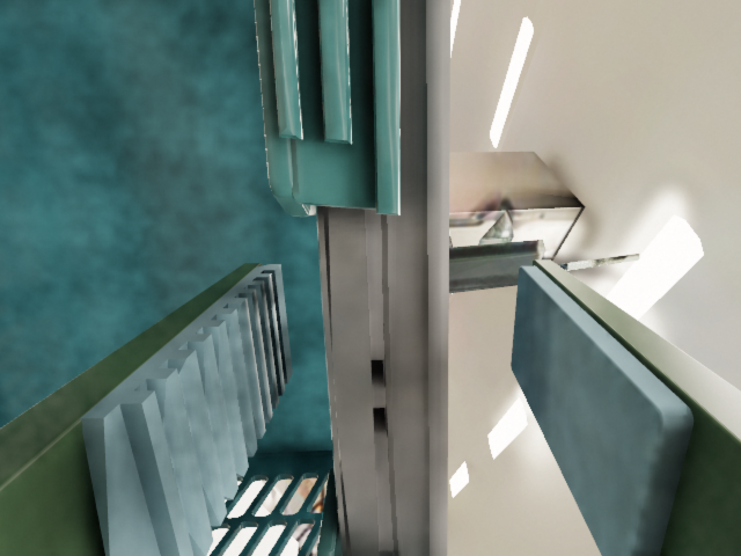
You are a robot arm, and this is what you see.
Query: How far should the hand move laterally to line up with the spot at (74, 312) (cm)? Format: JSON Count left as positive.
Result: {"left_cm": 15.4}
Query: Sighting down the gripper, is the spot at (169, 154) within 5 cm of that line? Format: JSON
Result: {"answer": false}
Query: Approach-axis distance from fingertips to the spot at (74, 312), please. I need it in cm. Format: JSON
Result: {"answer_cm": 10.4}
